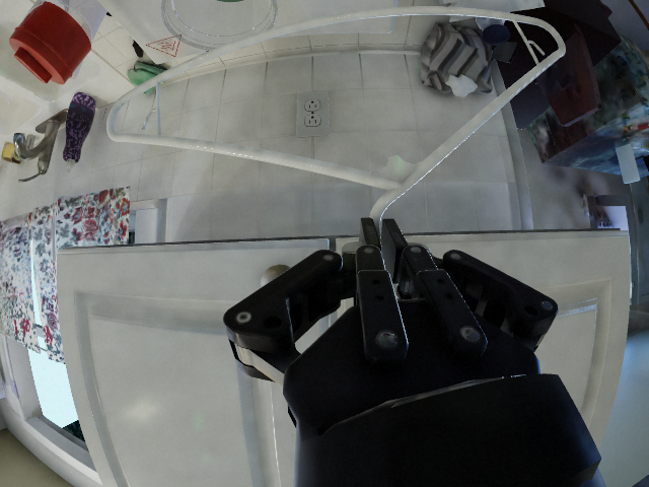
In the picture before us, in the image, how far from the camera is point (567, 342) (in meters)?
0.204

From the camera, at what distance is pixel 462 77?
1.552 ft

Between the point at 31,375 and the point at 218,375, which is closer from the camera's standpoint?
the point at 218,375

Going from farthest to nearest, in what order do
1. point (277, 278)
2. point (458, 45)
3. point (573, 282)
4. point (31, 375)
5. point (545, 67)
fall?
1. point (31, 375)
2. point (458, 45)
3. point (573, 282)
4. point (545, 67)
5. point (277, 278)

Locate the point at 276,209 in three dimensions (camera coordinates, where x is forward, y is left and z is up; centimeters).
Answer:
(56.1, 9.6, 6.8)

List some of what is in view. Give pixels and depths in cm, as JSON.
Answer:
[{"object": "white coat hanger", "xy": [400, 170], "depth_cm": 16.4}, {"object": "purple soap bottle", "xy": [78, 107], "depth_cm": 53.8}]

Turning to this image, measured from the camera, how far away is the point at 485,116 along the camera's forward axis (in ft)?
0.517

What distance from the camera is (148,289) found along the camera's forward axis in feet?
0.819

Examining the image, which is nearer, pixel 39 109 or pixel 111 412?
pixel 111 412

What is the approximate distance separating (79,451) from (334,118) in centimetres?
149.0

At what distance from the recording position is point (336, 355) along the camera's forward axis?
0.258 feet

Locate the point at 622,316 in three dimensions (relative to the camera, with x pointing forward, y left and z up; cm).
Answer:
(19.5, -34.8, -8.5)

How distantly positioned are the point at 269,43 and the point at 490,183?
58.0 cm

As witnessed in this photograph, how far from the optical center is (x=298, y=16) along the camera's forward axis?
0.894 ft

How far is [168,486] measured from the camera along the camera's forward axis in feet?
0.759

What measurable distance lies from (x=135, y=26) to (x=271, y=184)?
1.285 feet

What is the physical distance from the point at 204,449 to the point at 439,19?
816 millimetres

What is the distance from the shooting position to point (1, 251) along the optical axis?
61.9cm
